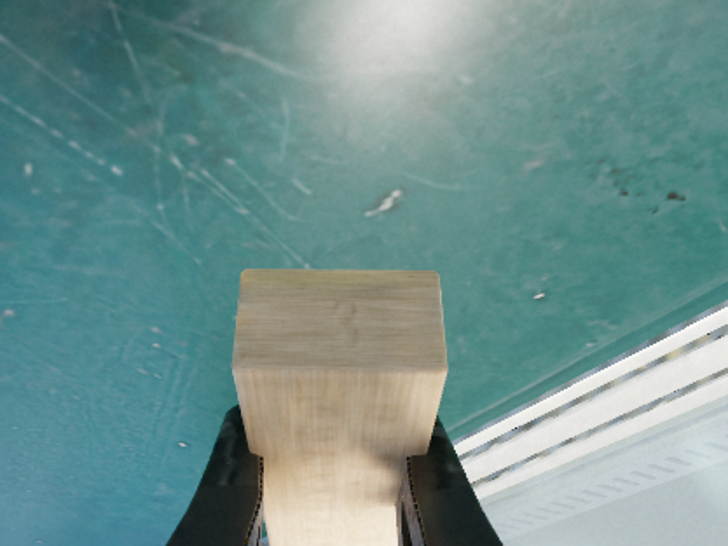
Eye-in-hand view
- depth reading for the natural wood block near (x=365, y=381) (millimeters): 90
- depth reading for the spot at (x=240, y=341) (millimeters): 90
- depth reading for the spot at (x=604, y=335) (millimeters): 293
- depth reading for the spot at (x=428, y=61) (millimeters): 181
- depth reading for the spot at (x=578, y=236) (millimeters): 241
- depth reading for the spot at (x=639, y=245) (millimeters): 246
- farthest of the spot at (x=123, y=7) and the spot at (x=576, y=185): spot at (x=576, y=185)
